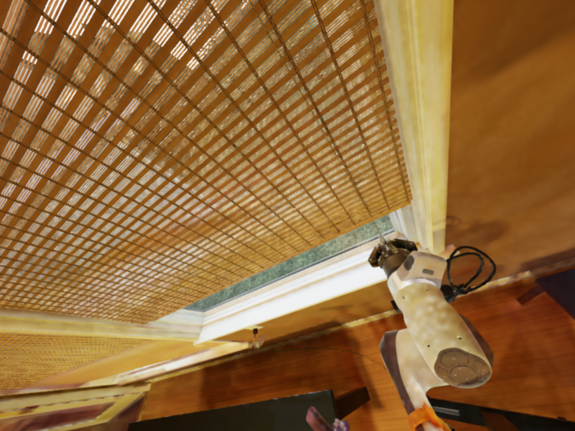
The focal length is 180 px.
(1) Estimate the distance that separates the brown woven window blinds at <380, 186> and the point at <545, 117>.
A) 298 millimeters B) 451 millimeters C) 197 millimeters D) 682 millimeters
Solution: A
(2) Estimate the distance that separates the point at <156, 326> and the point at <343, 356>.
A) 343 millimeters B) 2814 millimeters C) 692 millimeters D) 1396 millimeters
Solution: D
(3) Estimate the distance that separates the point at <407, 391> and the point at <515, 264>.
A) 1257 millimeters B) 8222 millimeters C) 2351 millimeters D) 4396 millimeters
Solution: A
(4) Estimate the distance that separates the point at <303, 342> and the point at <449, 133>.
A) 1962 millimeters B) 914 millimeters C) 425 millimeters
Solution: A
